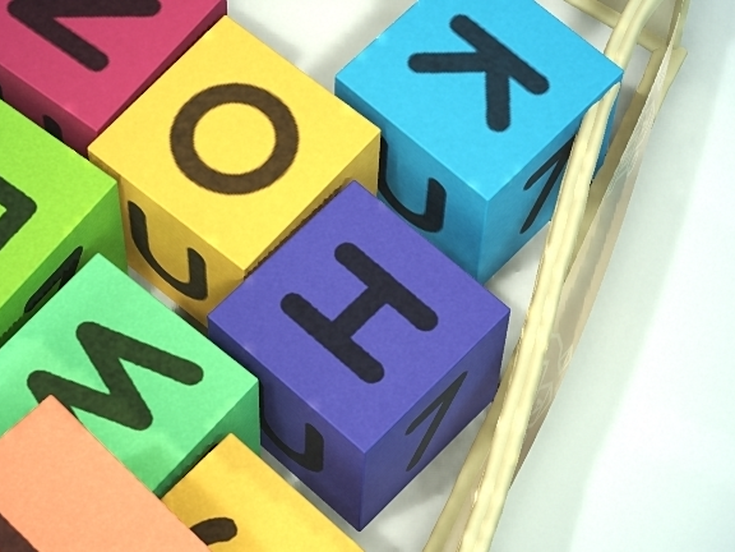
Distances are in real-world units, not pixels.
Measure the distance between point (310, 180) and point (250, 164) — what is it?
1.5cm

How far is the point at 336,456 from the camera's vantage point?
0.581 meters

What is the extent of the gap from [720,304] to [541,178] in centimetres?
6.0

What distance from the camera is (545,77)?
0.610 m

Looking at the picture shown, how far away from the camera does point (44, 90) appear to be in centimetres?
60.5

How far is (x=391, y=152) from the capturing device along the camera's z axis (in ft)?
2.021

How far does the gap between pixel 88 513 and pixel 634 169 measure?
0.180 metres

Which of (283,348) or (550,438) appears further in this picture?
(550,438)

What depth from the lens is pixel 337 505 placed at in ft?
1.987

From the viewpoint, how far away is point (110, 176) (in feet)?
1.952

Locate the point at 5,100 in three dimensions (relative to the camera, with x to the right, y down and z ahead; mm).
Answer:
(-88, -43, 623)

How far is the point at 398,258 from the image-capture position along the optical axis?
587 mm

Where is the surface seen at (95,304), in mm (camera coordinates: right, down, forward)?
(-62, 7, 580)

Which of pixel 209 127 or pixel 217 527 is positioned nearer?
pixel 217 527

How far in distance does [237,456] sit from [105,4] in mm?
123

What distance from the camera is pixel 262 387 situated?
1.922ft

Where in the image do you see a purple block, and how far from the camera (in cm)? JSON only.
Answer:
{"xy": [378, 323], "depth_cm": 58.0}

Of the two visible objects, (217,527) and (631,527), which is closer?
(217,527)
